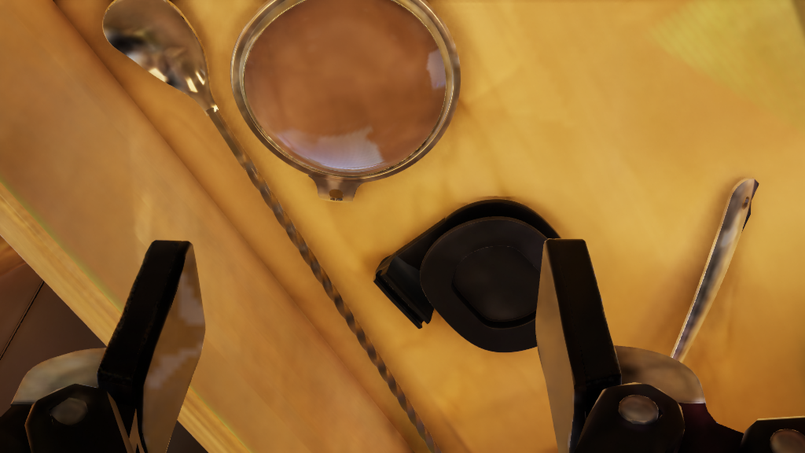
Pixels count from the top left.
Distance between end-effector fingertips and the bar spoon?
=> Approx. 17.6 centimeters
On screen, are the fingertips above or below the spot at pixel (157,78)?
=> Below
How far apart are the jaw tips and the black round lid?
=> Approx. 19.0 centimeters
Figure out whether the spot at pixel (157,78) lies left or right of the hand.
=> Left
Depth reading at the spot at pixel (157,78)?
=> Approx. 33.1 centimeters
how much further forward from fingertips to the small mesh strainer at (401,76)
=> Approx. 13.8 centimeters
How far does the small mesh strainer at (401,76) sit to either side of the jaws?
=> Right by 0.6 centimeters
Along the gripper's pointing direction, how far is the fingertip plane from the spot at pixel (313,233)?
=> Approx. 15.6 centimeters
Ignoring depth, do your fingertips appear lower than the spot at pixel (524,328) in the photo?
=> No
